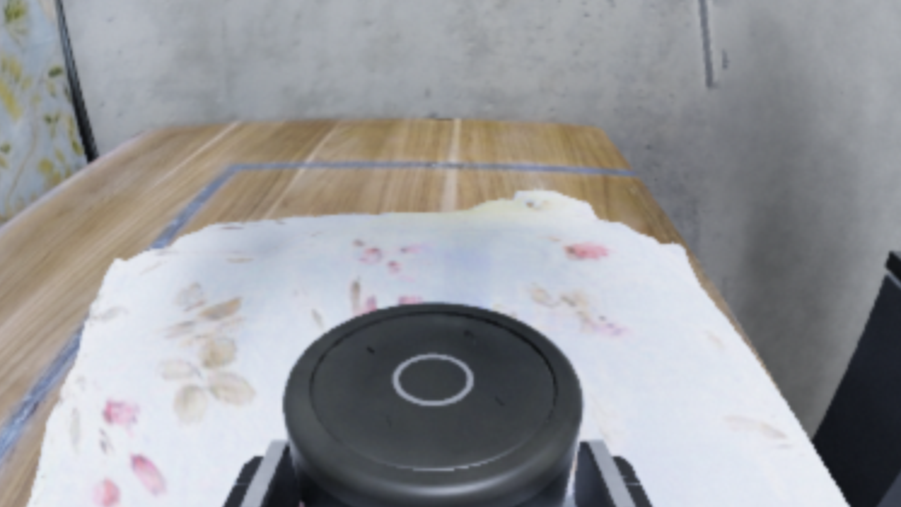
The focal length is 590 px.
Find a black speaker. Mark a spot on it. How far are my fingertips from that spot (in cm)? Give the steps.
Where the fingertips would meet: at (437, 457), depth ≈ 17.9 cm
Black speaker: at (378, 399), depth ≈ 14.5 cm
Forward = object depth - fingertip depth = 14.5 - 17.9 = -3.4 cm
Right of the fingertips ≈ -1.5 cm
Down from the fingertips ≈ -2.3 cm
Distance = sqrt(forward^2 + right^2 + down^2) = sqrt((-3.4)^2 + (-1.5)^2 + (-2.3)^2) = 4.4 cm
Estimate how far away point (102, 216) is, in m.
0.554
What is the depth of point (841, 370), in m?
1.051
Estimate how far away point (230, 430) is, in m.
0.233
